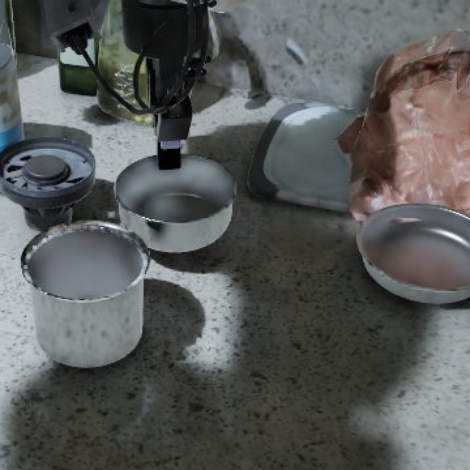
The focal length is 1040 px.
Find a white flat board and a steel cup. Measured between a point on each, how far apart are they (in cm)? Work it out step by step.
White flat board: pixel (286, 154), depth ≈ 111.0 cm
Steel cup: pixel (103, 306), depth ≈ 81.5 cm
Gap in the image plane ≈ 21.2 cm
Depth gap = 111.0 - 81.5 = 29.5 cm
Total distance = sqrt(gap in the image plane^2 + depth gap^2) = sqrt(21.2^2 + 29.5^2) = 36.3 cm
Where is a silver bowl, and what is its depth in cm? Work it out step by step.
Position in the image: (169, 212)
Edge pixels: (117, 202), (232, 202)
Span in the image = 232 - 117 = 115 px
True span ≈ 10.2 cm
Distance from the camera = focal length * true span / span in the image = 1040 * 10.2 / 115 = 92.2 cm
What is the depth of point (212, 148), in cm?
113.3
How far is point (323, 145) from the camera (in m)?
1.128
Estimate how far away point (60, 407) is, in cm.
81.9
